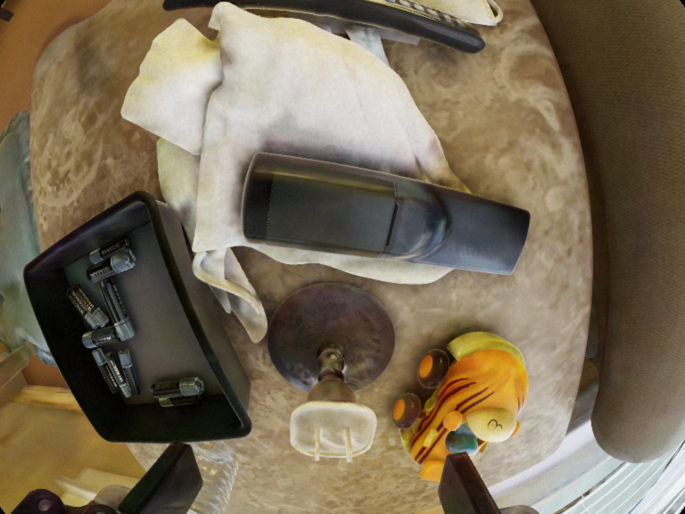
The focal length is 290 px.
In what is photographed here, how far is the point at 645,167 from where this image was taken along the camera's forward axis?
0.13m

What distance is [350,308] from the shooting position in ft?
0.63

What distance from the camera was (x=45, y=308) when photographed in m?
0.15

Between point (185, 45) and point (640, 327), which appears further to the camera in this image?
point (640, 327)

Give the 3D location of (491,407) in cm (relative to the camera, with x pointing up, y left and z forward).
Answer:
(-10.1, -10.0, 16.1)

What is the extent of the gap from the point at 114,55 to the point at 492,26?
0.33 metres

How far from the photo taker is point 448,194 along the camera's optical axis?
163 millimetres

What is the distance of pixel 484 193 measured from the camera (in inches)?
7.65

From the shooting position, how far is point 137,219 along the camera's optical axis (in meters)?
0.16

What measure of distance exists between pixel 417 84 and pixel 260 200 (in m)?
0.14

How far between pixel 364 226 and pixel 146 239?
0.16 metres

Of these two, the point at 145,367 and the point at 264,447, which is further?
the point at 264,447

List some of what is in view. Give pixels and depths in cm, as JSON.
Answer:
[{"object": "black battery", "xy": [106, 286], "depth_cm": 17.4}, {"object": "socket cap", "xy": [356, 426], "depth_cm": 11.6}]

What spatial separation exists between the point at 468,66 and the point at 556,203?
5.24 inches

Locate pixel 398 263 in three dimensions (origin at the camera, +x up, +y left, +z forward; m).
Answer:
(-0.004, -0.037, 0.191)

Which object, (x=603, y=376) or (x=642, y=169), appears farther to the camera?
(x=603, y=376)

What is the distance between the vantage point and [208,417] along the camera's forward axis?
7.14 inches

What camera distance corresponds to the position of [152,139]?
175 millimetres
